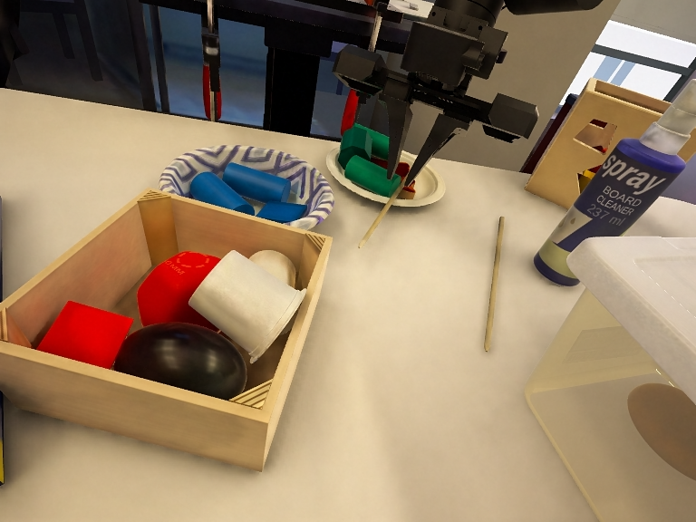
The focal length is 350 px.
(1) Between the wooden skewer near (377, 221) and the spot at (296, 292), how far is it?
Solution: Roughly 16 centimeters.
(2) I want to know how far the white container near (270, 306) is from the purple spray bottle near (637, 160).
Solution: Close to 30 centimeters.
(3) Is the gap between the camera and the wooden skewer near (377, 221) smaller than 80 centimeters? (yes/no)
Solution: Yes.
